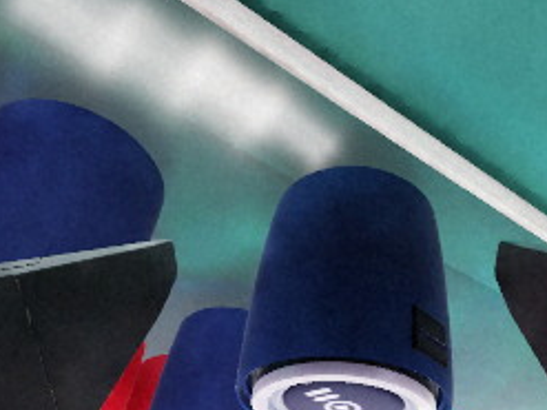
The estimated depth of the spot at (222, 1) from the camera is 18 centimeters.
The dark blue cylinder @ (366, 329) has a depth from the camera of 16 centimeters.
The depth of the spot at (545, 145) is 22 centimeters.
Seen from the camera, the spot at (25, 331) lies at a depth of 8 centimeters.
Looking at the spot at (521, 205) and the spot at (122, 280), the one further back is the spot at (521, 205).
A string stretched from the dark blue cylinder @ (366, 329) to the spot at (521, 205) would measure 12 centimeters.
